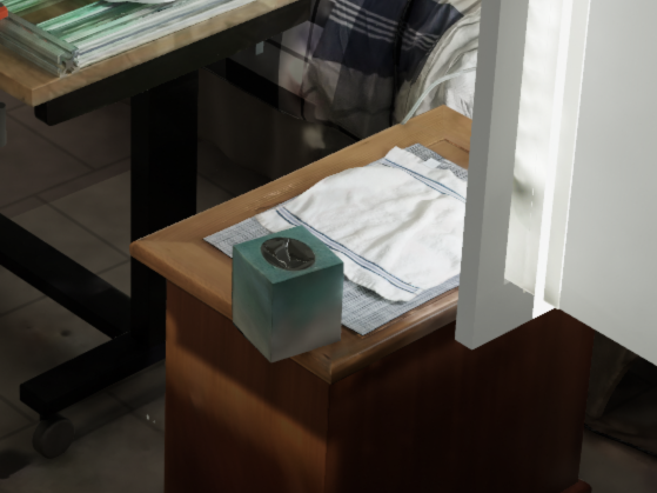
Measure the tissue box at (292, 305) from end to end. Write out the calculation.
Real size ≈ 16.6 cm
Edges: (270, 234), (306, 351)
Size in the image = sqrt((306 - 270)^2 + (351 - 234)^2) = 122 px
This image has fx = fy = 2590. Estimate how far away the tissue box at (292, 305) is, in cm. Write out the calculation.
Depth = focal length * real size / size in the image = 2590 * 16.6 / 122 = 352.4 cm
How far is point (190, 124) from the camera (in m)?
4.23
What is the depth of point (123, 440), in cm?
435.8
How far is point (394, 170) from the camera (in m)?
3.92
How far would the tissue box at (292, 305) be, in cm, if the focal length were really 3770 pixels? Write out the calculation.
Depth = focal length * real size / size in the image = 3770 * 16.6 / 122 = 513.0 cm
